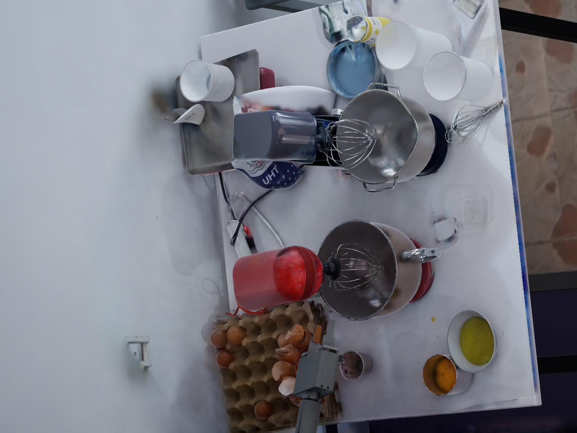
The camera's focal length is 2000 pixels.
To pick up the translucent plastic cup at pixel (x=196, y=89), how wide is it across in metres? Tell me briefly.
About 0.13 m across.

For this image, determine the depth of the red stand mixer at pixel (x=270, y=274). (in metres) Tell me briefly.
The depth is 4.37 m.

